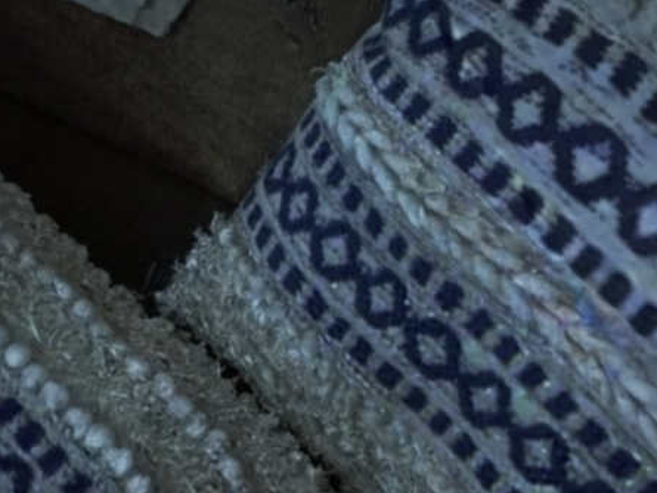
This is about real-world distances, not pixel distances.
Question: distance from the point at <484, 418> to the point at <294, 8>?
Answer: 31.5 cm

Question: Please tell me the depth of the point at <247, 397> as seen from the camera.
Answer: 62.6 cm

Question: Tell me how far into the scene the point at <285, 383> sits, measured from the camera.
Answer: 60.6 cm

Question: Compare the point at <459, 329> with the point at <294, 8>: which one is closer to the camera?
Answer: The point at <459, 329>

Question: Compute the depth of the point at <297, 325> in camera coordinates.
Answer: 57.7 cm

